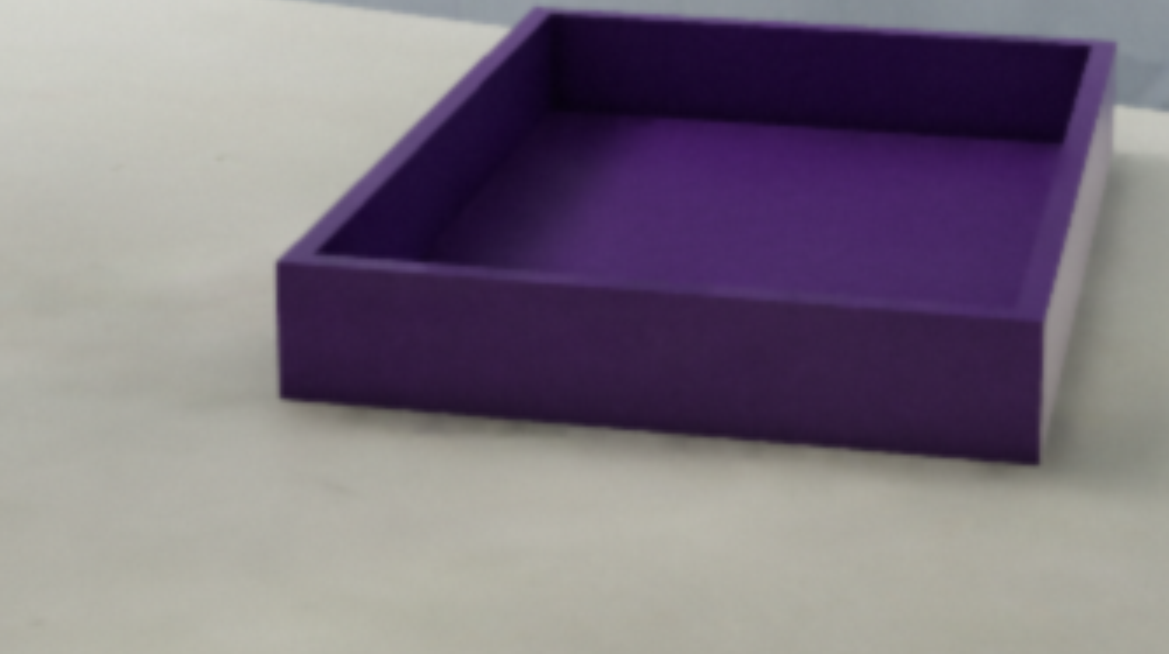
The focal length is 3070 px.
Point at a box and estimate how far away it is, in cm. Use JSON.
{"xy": [799, 152], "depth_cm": 102.6}
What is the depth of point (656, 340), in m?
0.792
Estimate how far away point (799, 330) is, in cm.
78.2
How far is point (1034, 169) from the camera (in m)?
1.007
